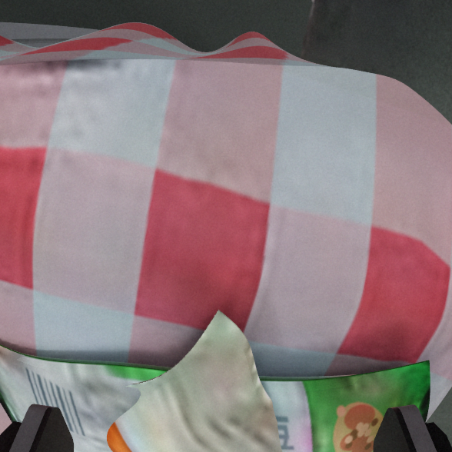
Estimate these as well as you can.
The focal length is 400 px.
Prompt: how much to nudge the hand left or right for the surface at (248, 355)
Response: 8 mm right

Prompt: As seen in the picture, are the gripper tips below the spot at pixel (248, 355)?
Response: yes

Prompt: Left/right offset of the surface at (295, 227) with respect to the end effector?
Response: 26 mm right

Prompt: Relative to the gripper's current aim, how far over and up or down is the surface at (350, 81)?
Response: 53 mm right / 77 mm up

